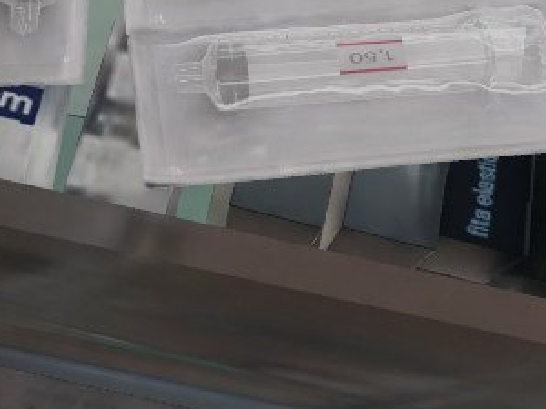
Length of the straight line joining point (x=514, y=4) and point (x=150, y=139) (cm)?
13.3

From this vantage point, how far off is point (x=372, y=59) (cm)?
22.9

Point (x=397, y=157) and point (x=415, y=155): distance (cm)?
0.6

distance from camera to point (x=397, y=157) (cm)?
24.7

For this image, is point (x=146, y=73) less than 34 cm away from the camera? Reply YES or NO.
YES

